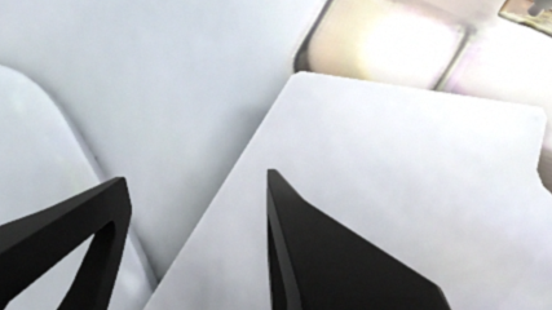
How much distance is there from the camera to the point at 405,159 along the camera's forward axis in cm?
15.8

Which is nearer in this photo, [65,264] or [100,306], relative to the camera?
[100,306]

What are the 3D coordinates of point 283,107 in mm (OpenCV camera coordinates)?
(3, -20, 167)

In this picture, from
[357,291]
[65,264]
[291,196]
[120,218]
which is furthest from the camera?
[65,264]

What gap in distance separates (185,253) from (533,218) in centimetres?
13.9

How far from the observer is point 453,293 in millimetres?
155

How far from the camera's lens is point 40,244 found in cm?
7.8

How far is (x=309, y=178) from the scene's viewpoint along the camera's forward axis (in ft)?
0.534

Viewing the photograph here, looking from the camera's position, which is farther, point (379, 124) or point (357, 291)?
point (379, 124)

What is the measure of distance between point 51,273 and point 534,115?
0.747ft

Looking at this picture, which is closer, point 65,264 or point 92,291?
point 92,291

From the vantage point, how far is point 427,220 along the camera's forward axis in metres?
0.157

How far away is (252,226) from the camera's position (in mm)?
167

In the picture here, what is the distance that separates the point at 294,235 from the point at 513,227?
0.121m

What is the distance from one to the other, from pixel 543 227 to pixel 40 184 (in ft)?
0.743

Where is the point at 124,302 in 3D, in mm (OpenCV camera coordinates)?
(-71, 70, 185)

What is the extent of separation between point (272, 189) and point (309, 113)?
7.2cm

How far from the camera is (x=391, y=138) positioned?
0.520ft

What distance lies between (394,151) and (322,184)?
0.031m

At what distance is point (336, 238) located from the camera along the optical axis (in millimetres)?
68

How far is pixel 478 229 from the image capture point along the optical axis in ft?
0.505

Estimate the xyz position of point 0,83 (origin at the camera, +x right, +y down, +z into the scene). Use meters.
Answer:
(-0.150, -0.039, 0.210)

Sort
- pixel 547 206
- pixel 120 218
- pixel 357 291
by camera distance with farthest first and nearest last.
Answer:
1. pixel 547 206
2. pixel 120 218
3. pixel 357 291
